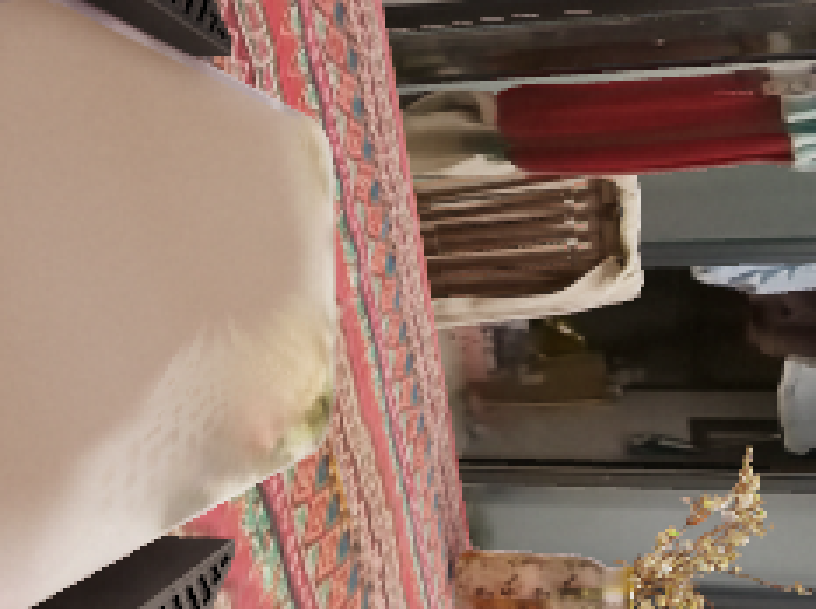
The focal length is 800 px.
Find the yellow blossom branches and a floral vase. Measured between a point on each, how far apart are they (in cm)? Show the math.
Yellow blossom branches: pixel (674, 575), depth ≈ 85.7 cm
Floral vase: pixel (509, 579), depth ≈ 84.9 cm
Difference across the image ≈ 17.7 cm
Depth difference = 85.7 − 84.9 = 0.8 cm
Straight-line distance = √(difference across the image² + depth difference²) = √(17.7² + 0.8²) = 17.7 cm
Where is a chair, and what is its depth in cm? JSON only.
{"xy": [593, 222], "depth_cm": 174.9}
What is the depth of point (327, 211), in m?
0.253
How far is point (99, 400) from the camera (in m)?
0.143
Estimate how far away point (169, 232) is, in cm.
16.6
